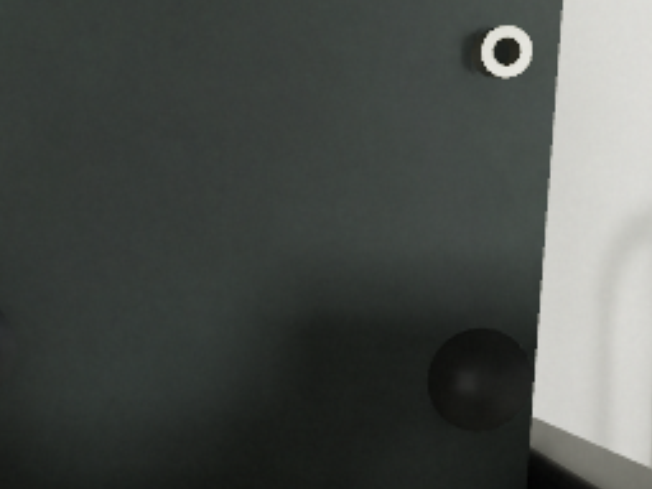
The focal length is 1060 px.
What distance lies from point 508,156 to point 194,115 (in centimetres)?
2.7

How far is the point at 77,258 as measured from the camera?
3.47 inches

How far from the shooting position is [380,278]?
9.4 cm

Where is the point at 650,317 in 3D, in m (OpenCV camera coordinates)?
(0.043, 0.010, 0.159)

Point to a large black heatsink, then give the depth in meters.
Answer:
(250, 44), 0.089 meters

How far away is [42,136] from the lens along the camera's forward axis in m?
0.086

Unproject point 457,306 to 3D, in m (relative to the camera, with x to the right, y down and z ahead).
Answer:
(0.011, 0.005, 0.096)

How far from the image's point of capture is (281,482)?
0.095 meters

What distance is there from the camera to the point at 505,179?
9.6 centimetres

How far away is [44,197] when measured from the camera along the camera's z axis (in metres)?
0.087

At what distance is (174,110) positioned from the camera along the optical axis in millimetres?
89

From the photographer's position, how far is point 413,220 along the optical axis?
0.095 m
